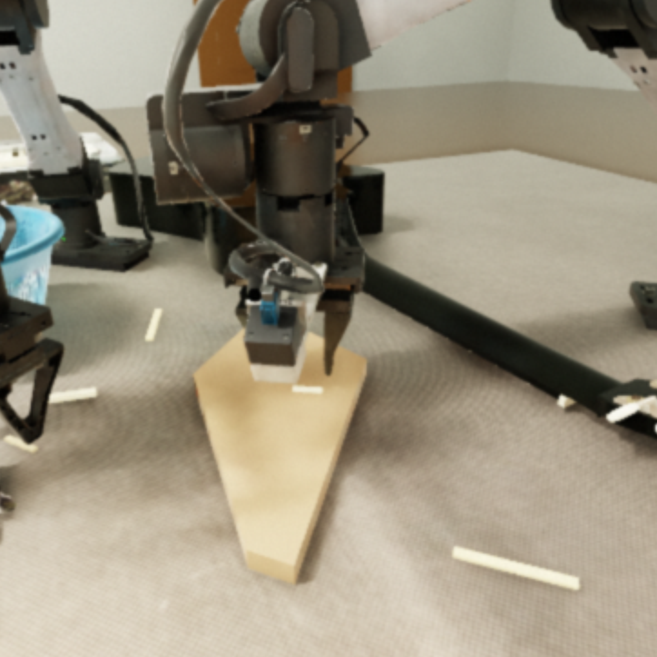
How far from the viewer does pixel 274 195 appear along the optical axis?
15.17 inches

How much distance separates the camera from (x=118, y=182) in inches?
35.36

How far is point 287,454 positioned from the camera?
1.332 feet

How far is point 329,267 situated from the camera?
1.364 feet

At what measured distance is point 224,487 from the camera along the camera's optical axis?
1.300 ft

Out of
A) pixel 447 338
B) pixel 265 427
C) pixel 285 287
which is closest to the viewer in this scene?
pixel 285 287

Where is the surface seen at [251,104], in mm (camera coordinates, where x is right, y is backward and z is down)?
(-47, -334, -135)

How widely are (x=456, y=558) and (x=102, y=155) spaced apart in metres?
1.096

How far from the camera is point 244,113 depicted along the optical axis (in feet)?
1.112

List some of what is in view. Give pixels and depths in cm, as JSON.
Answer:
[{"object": "cream saddle", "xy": [541, 572], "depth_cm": 34.0}]

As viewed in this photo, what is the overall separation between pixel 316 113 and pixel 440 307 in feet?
0.914

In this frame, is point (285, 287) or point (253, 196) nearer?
point (285, 287)

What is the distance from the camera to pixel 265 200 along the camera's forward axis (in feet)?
1.274

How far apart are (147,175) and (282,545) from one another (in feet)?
2.288

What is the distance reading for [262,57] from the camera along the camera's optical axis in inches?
13.20

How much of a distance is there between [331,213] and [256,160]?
2.51 inches

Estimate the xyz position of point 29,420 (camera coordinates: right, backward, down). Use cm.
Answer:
(-22.0, -40.4, 6.7)

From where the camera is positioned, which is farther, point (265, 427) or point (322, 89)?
point (265, 427)
